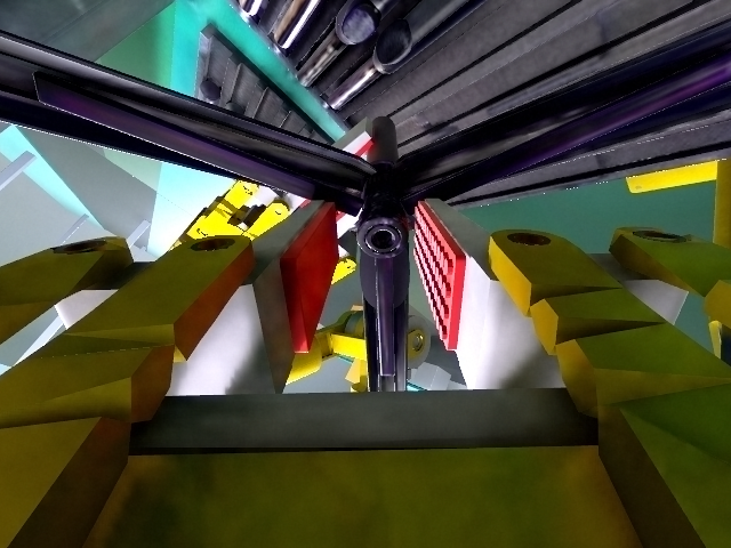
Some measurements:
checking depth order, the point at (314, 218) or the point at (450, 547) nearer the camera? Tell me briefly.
It looks like the point at (450, 547) is nearer.
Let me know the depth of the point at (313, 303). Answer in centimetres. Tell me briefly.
Estimated at 7 centimeters.
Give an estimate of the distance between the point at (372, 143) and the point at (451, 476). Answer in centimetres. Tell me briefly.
Roughly 15 centimeters in a straight line.
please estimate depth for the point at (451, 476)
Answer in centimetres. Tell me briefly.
2 centimeters from the camera.
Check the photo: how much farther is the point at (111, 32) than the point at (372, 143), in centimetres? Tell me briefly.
About 13 centimeters.
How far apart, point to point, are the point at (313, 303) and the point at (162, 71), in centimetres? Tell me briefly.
approx 62 centimeters
